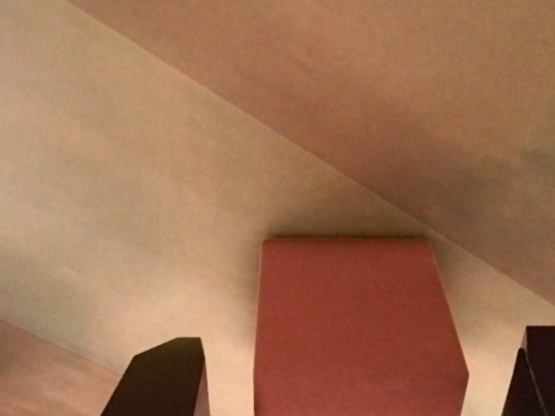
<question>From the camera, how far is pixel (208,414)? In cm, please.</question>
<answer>10.6 cm.</answer>
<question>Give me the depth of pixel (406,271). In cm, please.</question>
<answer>11.0 cm.</answer>
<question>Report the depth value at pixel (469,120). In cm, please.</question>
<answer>10.6 cm.</answer>
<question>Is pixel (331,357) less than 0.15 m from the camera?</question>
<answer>Yep.</answer>
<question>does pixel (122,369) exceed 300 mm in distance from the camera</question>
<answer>Nope.</answer>
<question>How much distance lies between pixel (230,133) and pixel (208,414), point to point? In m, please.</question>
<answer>0.042 m.</answer>
